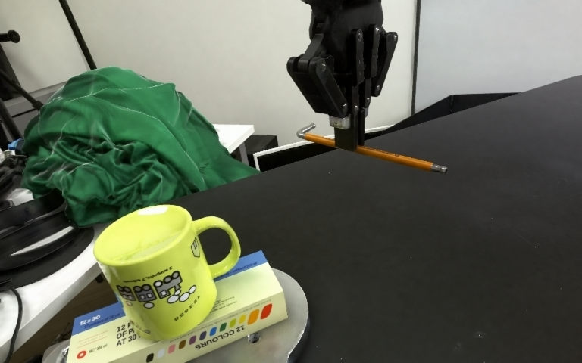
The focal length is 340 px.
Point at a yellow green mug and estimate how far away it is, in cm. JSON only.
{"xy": [172, 264], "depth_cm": 28.3}
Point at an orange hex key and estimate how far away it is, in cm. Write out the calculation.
Pixel: (370, 151)
Endpoints: (356, 148), (447, 171)
Apparent size = sqrt((447 - 356)^2 + (171 - 148)^2) = 94 px
Real size ≈ 8.0 cm
Distance = focal length * real size / apparent size = 340 * 8.0 / 94 = 28.9 cm
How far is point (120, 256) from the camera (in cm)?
27.8
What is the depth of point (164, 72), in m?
1.787
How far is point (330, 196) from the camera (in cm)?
60.3
